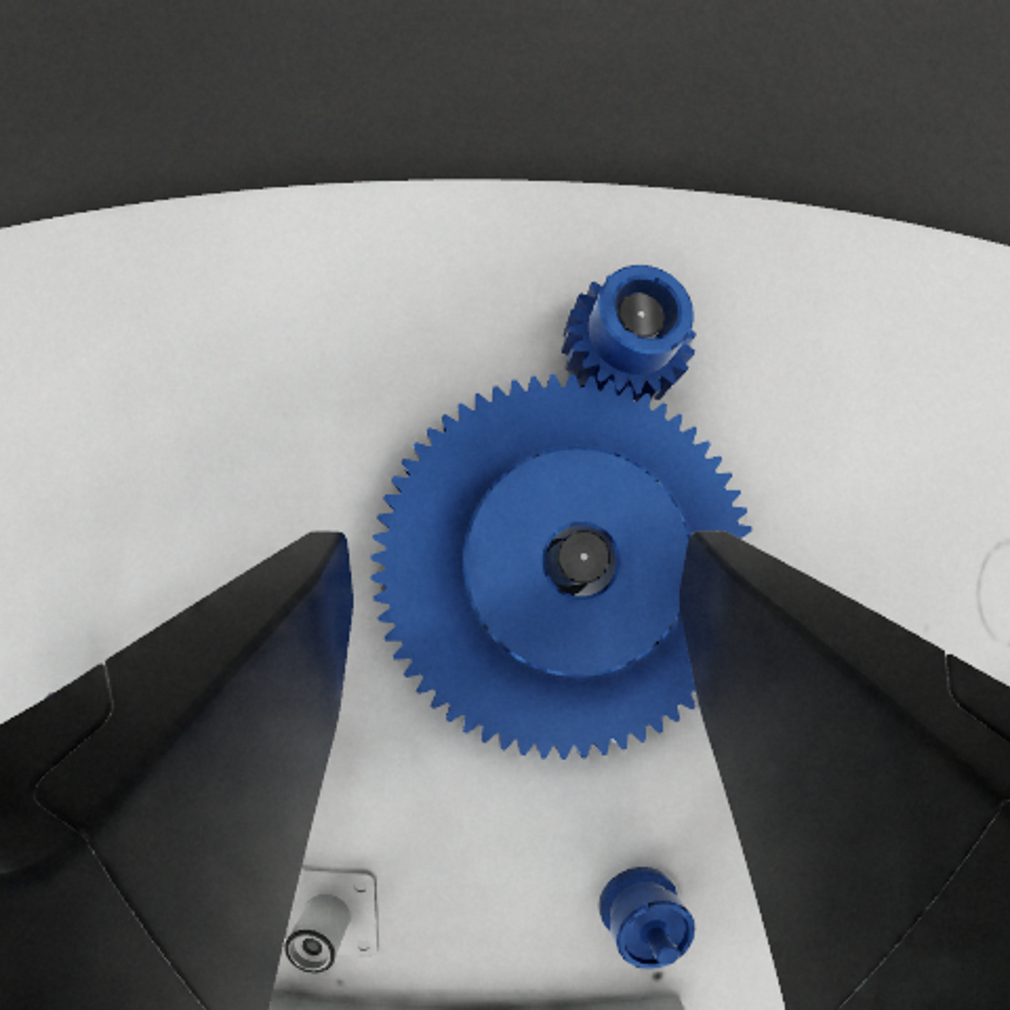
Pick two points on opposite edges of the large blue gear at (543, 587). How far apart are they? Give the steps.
Actual size ≈ 6.0 cm
Edges: (495, 734), (611, 381)
Apparent size = √((611 − 495)² + (734 − 381)²) = 372 px
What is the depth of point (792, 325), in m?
0.124
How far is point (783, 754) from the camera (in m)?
0.053
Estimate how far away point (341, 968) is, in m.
0.107
